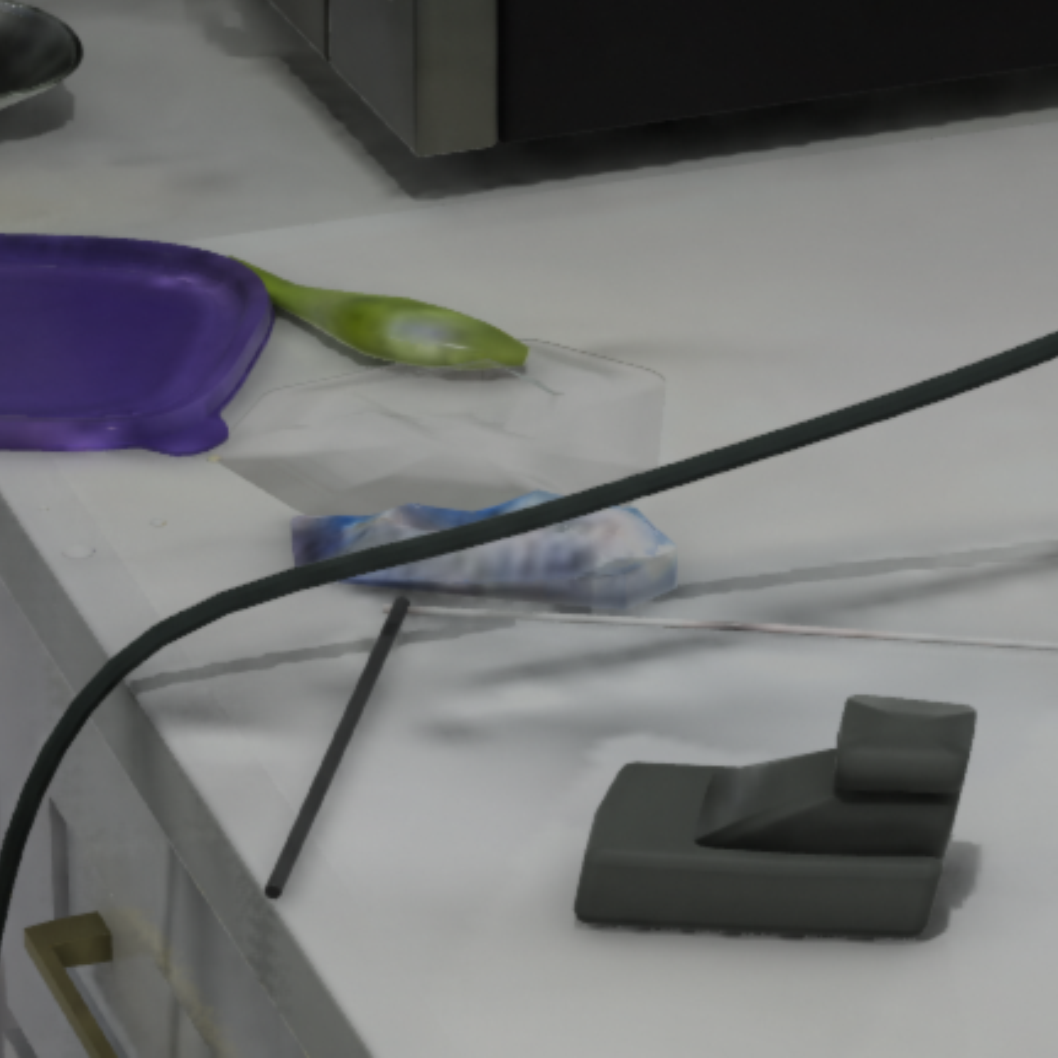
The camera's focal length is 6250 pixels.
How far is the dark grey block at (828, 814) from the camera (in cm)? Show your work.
True size: about 10.9 cm
Edges: (599, 805), (954, 819)
Size in the image = sqrt((954 - 599)^2 + (819 - 805)^2) = 355 px
Depth = focal length * true size / size in the image = 6250 * 10.9 / 355 = 191.9 cm
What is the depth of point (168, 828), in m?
2.008
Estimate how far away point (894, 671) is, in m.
2.038
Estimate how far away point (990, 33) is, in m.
2.436
